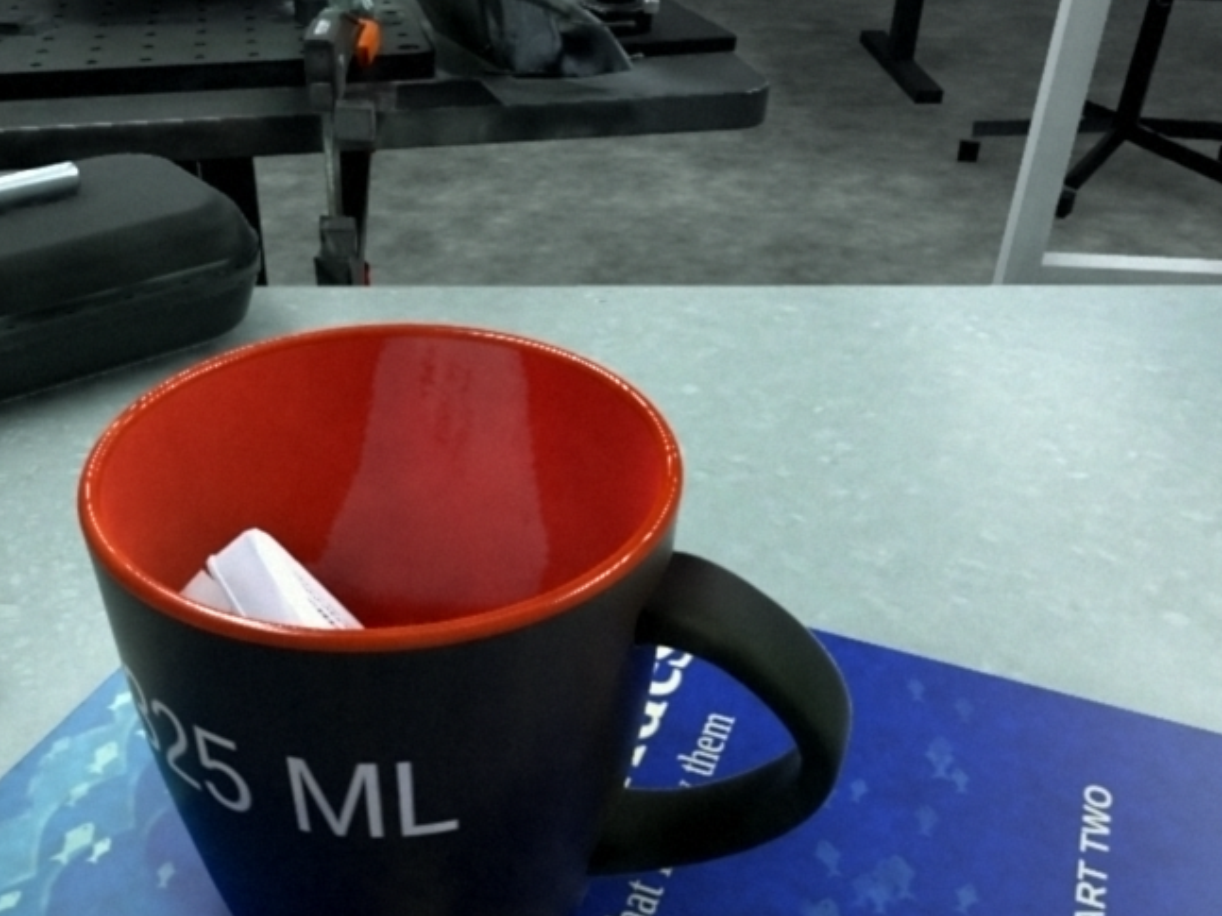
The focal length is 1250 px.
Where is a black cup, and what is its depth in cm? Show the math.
Location: (376, 463)
Opposite edges: (305, 332), (585, 896)
Size in the image = sqrt((585 - 305)^2 + (896 - 332)^2) = 630 px
True size ≈ 10.7 cm
Depth = focal length * true size / size in the image = 1250 * 10.7 / 630 = 21.2 cm
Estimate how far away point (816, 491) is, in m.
0.397
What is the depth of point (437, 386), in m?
0.225
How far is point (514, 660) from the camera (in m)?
0.158
